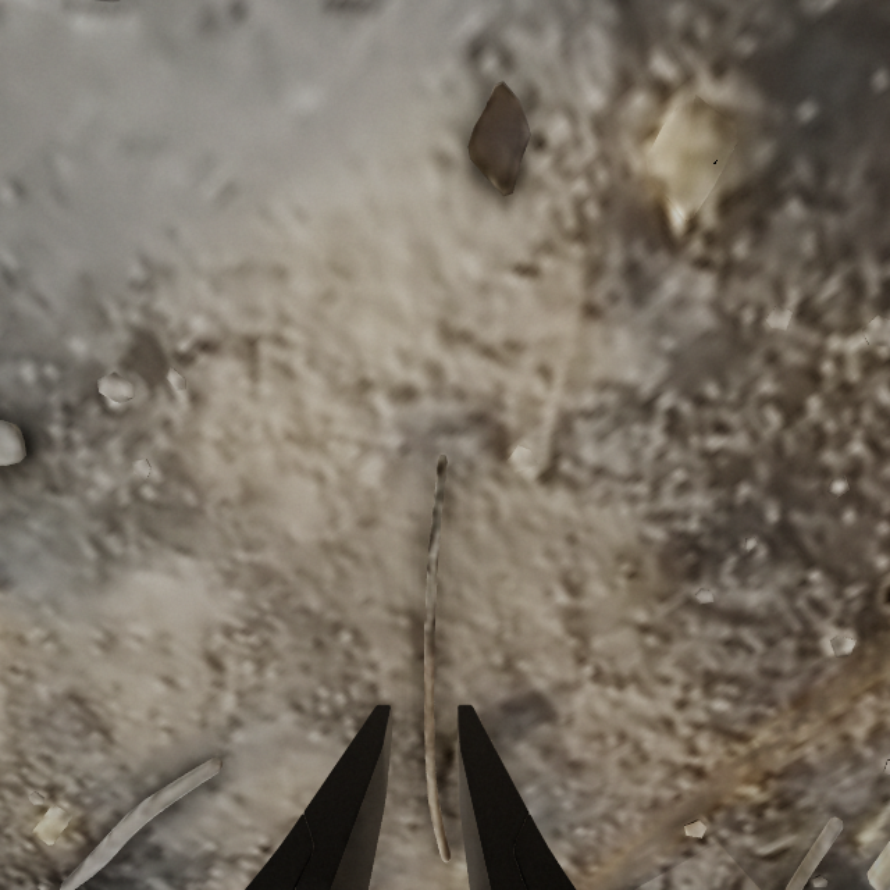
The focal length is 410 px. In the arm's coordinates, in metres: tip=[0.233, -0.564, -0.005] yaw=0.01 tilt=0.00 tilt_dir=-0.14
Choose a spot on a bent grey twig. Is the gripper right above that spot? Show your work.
Bent grey twig: at (111, 846)
Spot straight below the gripper: (426, 689)
Error right in the picture ≈ -0.105 m
Error up in the picture ≈ -0.059 m
Picture right, in the arm's axes = (cos(yaw), sin(yaw)) = (cos(0.01), sin(0.01)) = (1.000, 0.010)
Picture up, in the arm's axes = (-sin(yaw), cos(yaw)) = (-0.010, 1.000)
Move = error right × picture right + error up × picture up = -0.105 × (1.000, 0.010) + (-0.059) × (-0.010, 1.000) = (-0.104, -0.060) m
Goal = tip + move = (0.233, -0.564) + (-0.104, -0.060) = (0.129, -0.624) m
Length of the move = √((-0.104)² + (-0.060)²) = 0.120 m
Lined up (within 0.02 m)? 0.120 ≥ 0.02, so no
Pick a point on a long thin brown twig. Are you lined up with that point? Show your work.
Long thin brown twig: at (441, 476)
Spot straight below the gripper: (426, 689)
Error right in the picture ≈ 0.005 m
Error up in the picture ≈ 0.068 m
Picture right, in the arm's axes = (cos(yaw), sin(yaw)) = (cos(0.01), sin(0.01)) = (1.000, 0.010)
Picture up, in the arm's axes = (-sin(yaw), cos(yaw)) = (-0.010, 1.000)
Move = error right × picture right + error up × picture up = 0.005 × (1.000, 0.010) + 0.068 × (-0.010, 1.000) = (0.004, 0.068) m
Goal = tip + move = (0.233, -0.564) + (0.004, 0.068) = (0.237, -0.496) m
Length of the move = √(0.004² + 0.068²) = 0.068 m
Lined up (within 0.02 m)? 0.068 ≥ 0.02, so no
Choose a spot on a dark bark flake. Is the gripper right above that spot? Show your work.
Dark bark flake: at (488, 136)
Spot straight below the gripper: (426, 689)
Error right in the picture ≈ 0.015 m
Error up in the picture ≈ 0.148 m
Picture right, in the arm's axes = (cos(yaw), sin(yaw)) = (cos(0.01), sin(0.01)) = (1.000, 0.010)
Picture up, in the arm's axes = (-sin(yaw), cos(yaw)) = (-0.010, 1.000)
Move = error right × picture right + error up × picture up = 0.015 × (1.000, 0.010) + 0.148 × (-0.010, 1.000) = (0.014, 0.148) m
Goal = tip + move = (0.233, -0.564) + (0.014, 0.148) = (0.247, -0.416) m
Length of the move = √(0.014² + 0.148²) = 0.149 m
Lined up (within 0.02 m)? 0.149 ≥ 0.02, so no
